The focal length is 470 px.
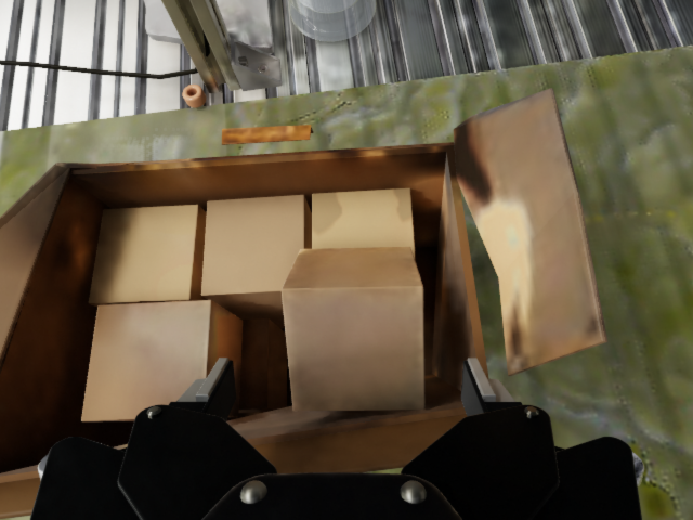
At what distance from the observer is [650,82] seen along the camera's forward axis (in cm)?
39.6

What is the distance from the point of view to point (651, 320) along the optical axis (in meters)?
0.33

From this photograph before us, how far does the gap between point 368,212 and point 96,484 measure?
7.17 inches

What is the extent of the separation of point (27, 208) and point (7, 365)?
0.07 meters

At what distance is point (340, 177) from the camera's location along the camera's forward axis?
255 millimetres

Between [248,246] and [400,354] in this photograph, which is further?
[248,246]

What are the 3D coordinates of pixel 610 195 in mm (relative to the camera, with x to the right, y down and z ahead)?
(209, -51, 367)

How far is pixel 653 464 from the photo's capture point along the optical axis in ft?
1.00

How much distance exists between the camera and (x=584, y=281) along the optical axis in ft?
0.55

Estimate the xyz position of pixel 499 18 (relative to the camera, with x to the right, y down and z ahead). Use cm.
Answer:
(14.1, -22.2, 43.1)

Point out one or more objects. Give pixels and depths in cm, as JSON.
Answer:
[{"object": "light brown block", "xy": [331, 338], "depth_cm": 19.6}]

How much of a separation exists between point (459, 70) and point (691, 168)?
0.20 meters

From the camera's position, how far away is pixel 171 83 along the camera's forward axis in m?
0.44

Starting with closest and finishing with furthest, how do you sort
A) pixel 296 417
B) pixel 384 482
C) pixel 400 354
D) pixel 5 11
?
pixel 384 482 < pixel 400 354 < pixel 296 417 < pixel 5 11

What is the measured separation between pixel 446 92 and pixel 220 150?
202 millimetres

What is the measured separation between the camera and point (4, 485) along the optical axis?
20.0 cm

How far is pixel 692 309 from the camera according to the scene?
13.15 inches

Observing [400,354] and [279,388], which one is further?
[279,388]
